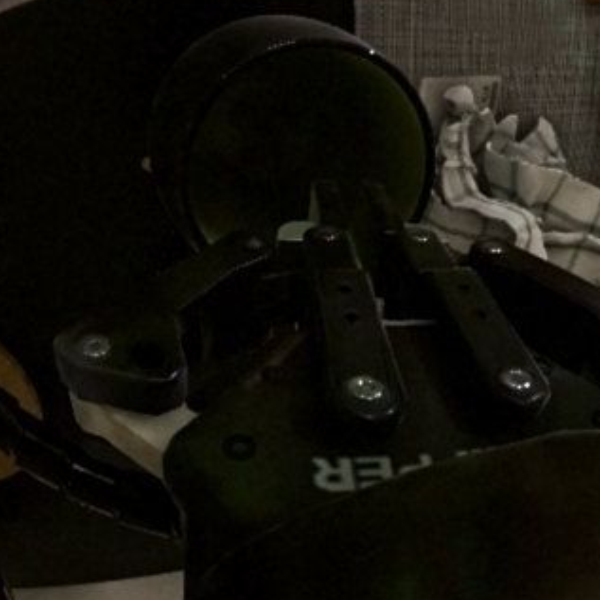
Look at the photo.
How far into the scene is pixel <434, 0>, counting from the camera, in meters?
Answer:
0.241 meters
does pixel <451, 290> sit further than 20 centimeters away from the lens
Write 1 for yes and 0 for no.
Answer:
0
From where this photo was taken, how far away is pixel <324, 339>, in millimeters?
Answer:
88 millimeters
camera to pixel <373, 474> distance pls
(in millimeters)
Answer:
73 millimeters
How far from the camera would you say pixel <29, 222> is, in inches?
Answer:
10.0 inches
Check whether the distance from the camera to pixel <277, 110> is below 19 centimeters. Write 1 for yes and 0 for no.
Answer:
0
